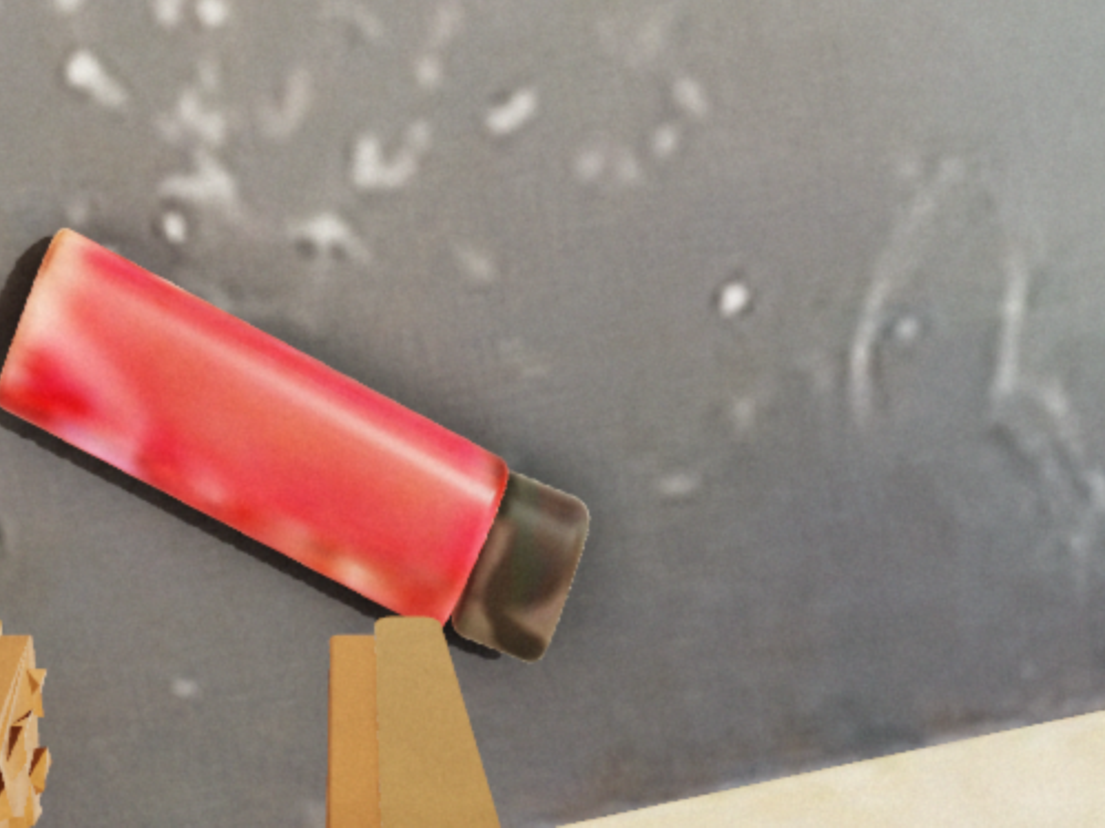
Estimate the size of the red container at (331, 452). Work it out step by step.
Real span ≈ 7.7 cm
Edges: (23, 312), (566, 594)
Apparent span = √((566 - 23)² + (594 - 312)²) = 612 px
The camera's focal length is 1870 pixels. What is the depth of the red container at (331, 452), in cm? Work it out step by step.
Depth = focal length · real span / apparent span = 1870 · 7.7 / 612 = 23.5 cm
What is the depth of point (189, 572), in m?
0.251
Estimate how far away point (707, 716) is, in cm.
25.3
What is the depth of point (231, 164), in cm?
23.7
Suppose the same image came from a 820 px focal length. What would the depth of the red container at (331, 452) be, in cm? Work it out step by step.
Depth = focal length · real span / apparent span = 820 · 7.7 / 612 = 10.3 cm
